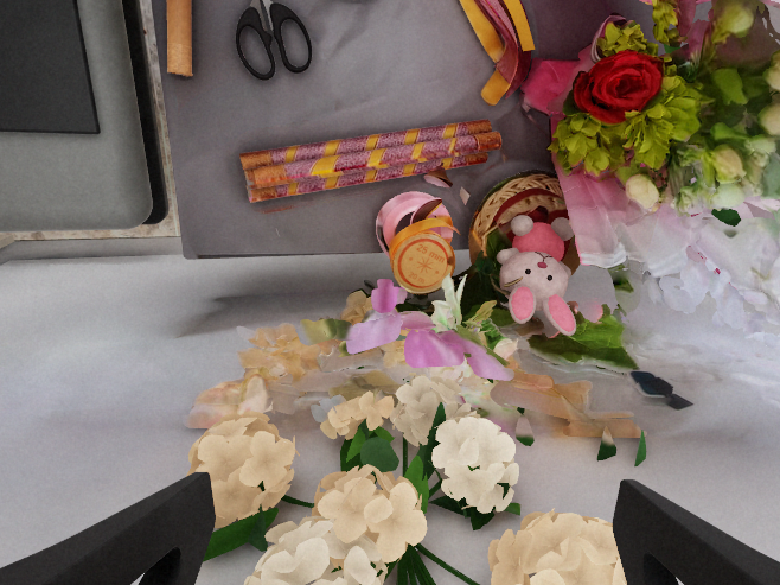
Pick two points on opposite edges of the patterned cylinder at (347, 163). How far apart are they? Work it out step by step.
Physical size ≈ 24.8 cm
Opposite edges: (245, 179), (501, 141)
Size in pixels = √((501 - 245)² + (179 - 141)²) = 259 px
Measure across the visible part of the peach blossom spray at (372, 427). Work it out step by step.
Physical size ≈ 33.0 cm
Opposite edges: (188, 427), (639, 427)
Size in pixels = 639 - 188 = 451 px
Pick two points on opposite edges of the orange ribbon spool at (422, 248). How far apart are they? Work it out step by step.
Physical size ≈ 7.5 cm
Opposite edges: (415, 294), (428, 218)
Size in pixels = √((428 - 415)² + (294 - 218)²) = 77 px
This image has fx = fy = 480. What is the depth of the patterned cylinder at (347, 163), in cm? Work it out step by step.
Depth = focal length · physical size / size in pixels = 480 · 24.8 / 259 = 46.0 cm
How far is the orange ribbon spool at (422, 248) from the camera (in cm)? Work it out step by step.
Depth = focal length · physical size / size in pixels = 480 · 7.5 / 77 = 46.8 cm
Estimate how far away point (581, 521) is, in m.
0.207
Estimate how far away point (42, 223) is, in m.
0.669
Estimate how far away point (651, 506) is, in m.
0.092
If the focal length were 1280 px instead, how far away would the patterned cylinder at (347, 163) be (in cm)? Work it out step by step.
Depth = focal length · physical size / size in pixels = 1280 · 24.8 / 259 = 122.6 cm
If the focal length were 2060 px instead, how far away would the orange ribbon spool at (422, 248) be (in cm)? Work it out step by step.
Depth = focal length · physical size / size in pixels = 2060 · 7.5 / 77 = 200.6 cm
